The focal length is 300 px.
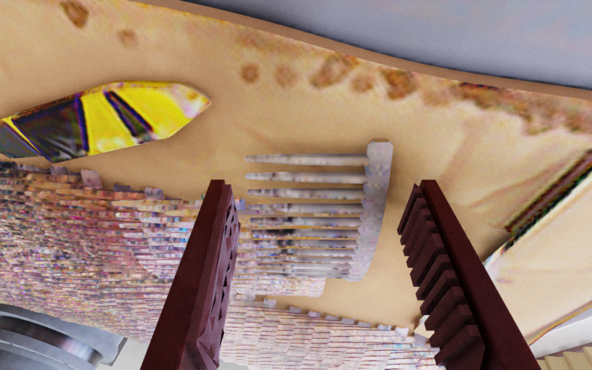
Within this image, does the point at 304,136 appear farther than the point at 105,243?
No

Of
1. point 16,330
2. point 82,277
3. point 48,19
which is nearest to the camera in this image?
point 48,19

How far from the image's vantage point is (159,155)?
11.0 cm

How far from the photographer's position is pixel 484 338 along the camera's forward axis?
0.059 m

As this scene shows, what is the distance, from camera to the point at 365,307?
0.524ft

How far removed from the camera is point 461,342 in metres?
0.062

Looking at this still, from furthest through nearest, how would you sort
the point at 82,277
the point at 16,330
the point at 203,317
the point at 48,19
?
the point at 16,330, the point at 82,277, the point at 48,19, the point at 203,317

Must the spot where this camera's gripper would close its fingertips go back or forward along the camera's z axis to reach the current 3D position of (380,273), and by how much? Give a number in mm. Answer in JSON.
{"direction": "forward", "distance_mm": 40}

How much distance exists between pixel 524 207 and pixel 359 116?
0.196ft

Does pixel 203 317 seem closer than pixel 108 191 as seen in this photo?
Yes

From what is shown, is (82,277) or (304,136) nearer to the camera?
(304,136)

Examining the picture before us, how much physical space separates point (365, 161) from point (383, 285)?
0.261ft

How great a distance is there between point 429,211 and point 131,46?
9.1 cm

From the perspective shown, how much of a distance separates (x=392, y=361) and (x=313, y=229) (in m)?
0.118

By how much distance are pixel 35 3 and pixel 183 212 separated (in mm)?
73

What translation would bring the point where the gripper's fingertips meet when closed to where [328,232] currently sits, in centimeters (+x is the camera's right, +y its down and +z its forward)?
(0.3, 0.9, 0.5)

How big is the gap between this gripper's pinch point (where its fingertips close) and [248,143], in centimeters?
3.1

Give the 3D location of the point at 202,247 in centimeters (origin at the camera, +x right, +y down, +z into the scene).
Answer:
(-2.2, 1.5, 7.1)

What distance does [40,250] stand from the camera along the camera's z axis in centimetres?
17.9

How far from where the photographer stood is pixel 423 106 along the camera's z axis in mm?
78

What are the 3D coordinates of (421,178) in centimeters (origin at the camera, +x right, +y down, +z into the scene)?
(3.9, -0.2, 9.5)

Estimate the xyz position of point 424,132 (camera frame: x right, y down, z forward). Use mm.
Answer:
(35, -15, 83)

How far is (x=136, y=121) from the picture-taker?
9.6 cm

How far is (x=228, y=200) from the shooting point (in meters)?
0.084

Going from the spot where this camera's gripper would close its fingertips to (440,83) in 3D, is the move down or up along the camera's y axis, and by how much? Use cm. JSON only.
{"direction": "up", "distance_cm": 3.1}

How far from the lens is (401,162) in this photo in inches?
3.62
